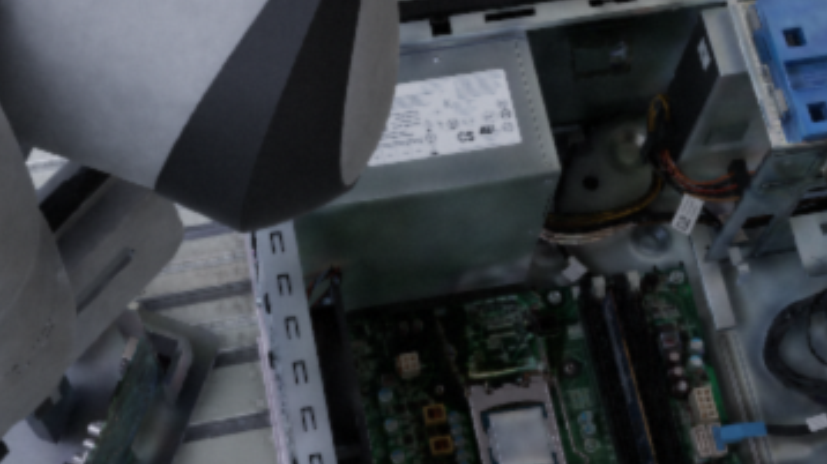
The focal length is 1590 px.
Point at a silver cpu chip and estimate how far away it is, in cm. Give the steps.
Pixel: (513, 430)
Endpoints: (489, 446), (549, 434)
Span in pixels = √((549 − 489)² + (446 − 434)²) = 61 px
Physical span ≈ 3.3 cm
Depth = focal length × physical span / span in pixels = 1590 × 3.3 / 61 = 86.0 cm
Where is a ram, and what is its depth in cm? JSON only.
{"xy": [622, 356], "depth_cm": 87.5}
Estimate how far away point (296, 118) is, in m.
0.46
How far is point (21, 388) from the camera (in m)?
0.54
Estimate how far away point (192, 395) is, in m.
0.90
